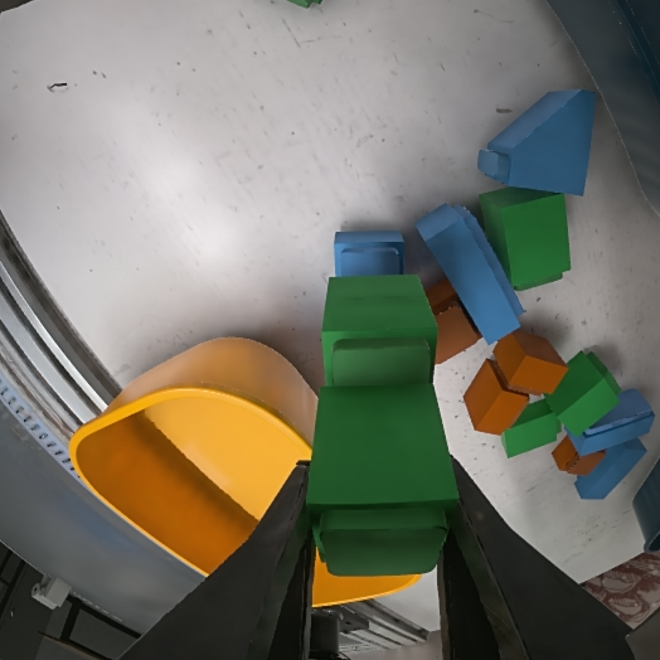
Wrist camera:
What's the distance to the brown toy brick at [538, 362] from the camera position (m)?
0.182
Looking at this photo, what's the depth of the green notched toy brick at [403, 485] (m)?
0.077
Tell me how far into the scene the orange-brown toy brick at [499, 415] sits, measured from the camera. (Unit: m)
0.201
Range to the blue toy brick at [457, 250] (m)?
0.155
